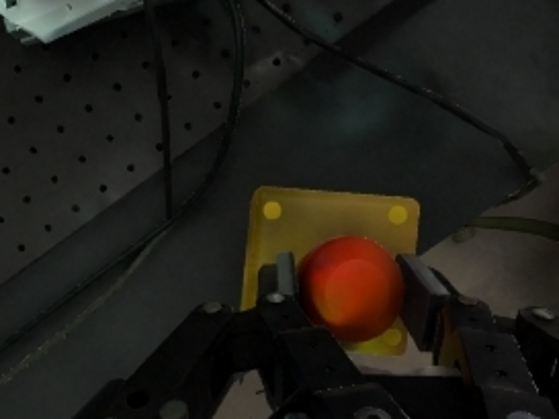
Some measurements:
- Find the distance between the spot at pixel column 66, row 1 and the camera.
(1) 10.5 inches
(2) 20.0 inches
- (1) 10.5 inches
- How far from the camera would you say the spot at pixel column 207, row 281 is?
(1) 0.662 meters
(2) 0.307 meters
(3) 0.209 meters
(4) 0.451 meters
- (2) 0.307 meters
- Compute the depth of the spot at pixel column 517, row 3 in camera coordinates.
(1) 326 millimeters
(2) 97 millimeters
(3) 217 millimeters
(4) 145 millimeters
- (1) 326 millimeters
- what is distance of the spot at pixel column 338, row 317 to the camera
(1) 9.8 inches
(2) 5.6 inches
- (2) 5.6 inches
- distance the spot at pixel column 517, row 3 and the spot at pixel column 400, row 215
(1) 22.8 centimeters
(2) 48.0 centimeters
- (1) 22.8 centimeters
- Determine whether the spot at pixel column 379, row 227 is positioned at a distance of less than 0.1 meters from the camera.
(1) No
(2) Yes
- (1) No
